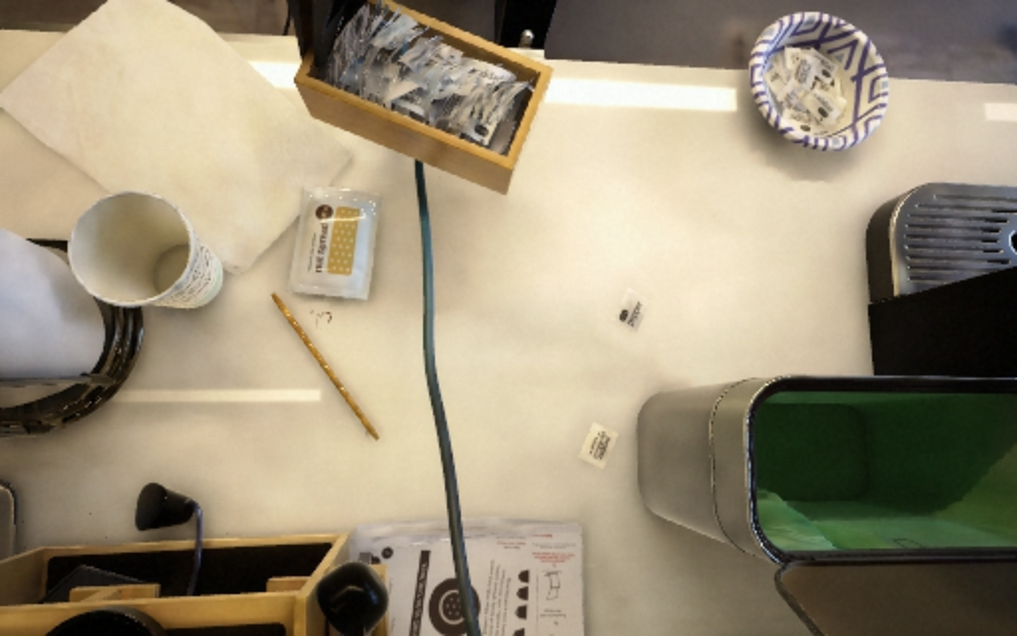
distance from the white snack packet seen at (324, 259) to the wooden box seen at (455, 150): 18 centimeters
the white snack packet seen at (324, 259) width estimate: 7 centimeters
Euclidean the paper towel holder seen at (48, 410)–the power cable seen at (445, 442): 35 centimeters
